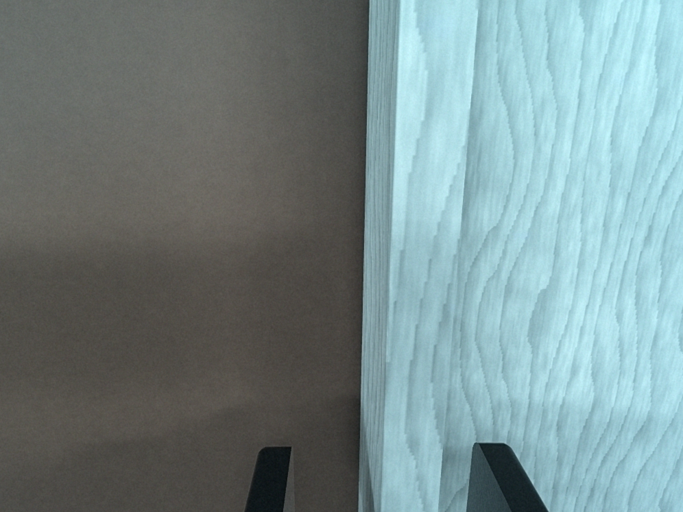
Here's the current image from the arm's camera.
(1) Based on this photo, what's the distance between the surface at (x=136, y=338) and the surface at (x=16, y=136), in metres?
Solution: About 0.049 metres apart.
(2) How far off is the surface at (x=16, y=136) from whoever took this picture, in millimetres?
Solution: The surface at (x=16, y=136) sits about 90 millimetres away.
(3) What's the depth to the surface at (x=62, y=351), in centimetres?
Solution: It's roughly 10.2 centimetres from the lens.
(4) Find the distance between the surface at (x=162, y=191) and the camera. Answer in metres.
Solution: Roughly 0.093 metres.
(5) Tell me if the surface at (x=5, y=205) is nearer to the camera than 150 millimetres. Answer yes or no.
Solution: yes
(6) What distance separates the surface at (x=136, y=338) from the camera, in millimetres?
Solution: 101 millimetres from the camera.
